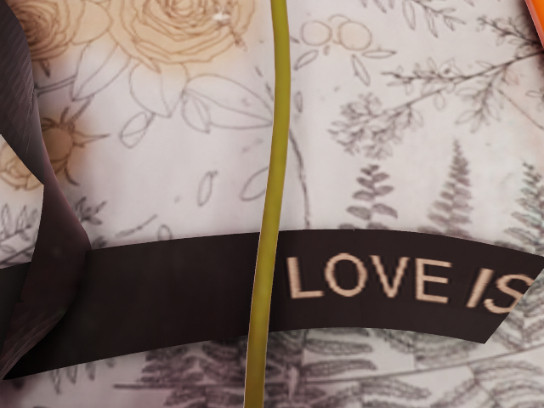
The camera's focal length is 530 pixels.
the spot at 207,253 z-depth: 12 centimeters.
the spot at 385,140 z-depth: 13 centimeters.
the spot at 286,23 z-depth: 12 centimeters.
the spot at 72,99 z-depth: 14 centimeters.
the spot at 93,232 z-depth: 12 centimeters.
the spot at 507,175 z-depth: 13 centimeters.
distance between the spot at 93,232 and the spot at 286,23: 7 centimeters.
